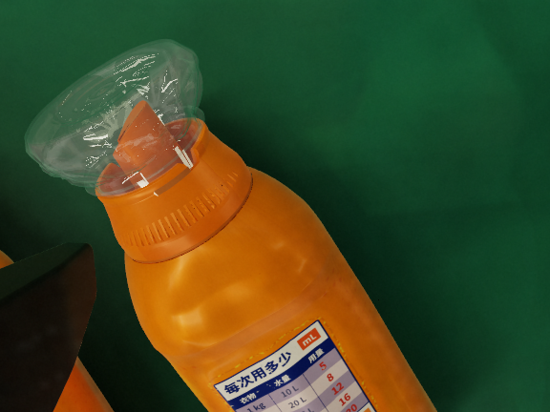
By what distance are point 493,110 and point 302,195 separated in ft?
0.334

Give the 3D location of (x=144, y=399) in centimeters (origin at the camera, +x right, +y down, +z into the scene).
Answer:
(-6.6, 9.8, 32.8)

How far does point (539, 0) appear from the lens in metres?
0.291

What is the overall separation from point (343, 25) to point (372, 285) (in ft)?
0.449

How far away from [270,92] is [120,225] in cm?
8.9

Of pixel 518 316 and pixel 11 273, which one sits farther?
pixel 518 316

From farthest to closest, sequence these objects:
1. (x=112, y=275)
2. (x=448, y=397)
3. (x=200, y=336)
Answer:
(x=448, y=397) → (x=112, y=275) → (x=200, y=336)

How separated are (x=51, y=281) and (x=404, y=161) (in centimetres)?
23.7

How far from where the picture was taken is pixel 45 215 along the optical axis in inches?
10.68

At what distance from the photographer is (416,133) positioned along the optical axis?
0.997ft

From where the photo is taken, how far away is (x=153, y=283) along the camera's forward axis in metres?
0.232

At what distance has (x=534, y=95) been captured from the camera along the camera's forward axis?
31.3cm

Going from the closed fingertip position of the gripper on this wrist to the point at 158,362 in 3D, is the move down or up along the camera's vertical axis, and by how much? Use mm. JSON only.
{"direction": "down", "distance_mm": 65}

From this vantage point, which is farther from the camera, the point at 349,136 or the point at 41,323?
the point at 349,136

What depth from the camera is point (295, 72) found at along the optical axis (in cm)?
27.4

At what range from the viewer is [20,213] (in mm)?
268

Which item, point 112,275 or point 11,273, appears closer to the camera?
point 11,273

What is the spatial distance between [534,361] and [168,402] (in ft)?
0.744

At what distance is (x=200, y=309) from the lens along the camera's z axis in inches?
9.04

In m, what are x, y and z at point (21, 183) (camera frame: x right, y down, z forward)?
(-0.102, -0.009, 0.263)

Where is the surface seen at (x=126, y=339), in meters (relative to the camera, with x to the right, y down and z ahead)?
(-0.071, 0.063, 0.309)

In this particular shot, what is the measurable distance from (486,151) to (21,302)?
274 mm

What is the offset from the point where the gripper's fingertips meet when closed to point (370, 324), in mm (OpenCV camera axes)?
(29, 37, 158)

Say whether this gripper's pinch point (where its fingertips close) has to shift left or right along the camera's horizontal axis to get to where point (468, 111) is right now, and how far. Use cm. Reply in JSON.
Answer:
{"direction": "right", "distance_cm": 8.1}

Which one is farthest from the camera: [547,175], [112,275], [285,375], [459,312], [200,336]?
[459,312]

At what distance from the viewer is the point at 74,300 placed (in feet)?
0.337

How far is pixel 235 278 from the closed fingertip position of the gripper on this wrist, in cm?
11.8
